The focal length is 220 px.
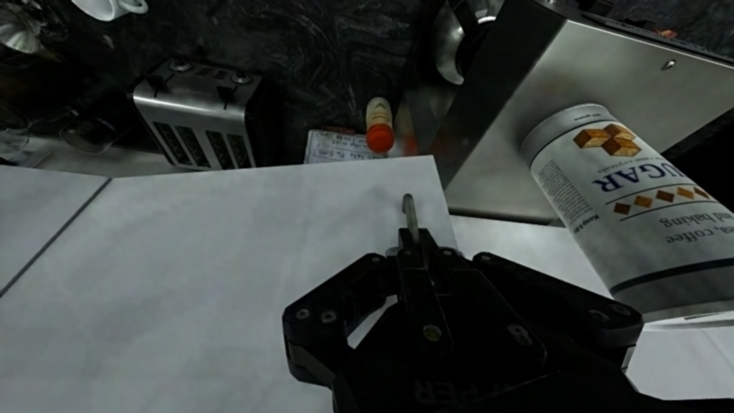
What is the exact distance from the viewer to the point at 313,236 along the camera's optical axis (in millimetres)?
200

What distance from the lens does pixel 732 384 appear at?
268mm

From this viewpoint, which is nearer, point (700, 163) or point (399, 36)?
point (399, 36)

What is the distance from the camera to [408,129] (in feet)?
1.69

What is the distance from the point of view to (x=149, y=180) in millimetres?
269

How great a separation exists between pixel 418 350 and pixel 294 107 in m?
0.75

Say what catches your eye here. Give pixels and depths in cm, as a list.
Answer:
- toaster (229, 105): 50.6 cm
- sugar canister (666, 236): 13.7 cm
- dark jar (110, 107): 62.2 cm

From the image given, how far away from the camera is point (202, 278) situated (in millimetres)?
185

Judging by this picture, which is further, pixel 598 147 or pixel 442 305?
pixel 598 147

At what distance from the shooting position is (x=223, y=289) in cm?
17.8

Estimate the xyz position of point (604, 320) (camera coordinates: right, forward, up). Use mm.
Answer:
(79, 74, -38)

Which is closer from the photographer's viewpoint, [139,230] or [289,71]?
[139,230]

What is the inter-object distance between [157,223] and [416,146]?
1.352ft

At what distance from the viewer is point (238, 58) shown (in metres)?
0.57

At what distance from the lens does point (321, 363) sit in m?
0.07

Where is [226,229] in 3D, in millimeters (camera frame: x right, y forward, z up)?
(-136, 213, -23)

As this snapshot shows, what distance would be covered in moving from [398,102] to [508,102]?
1.548 feet

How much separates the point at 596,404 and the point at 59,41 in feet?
3.40
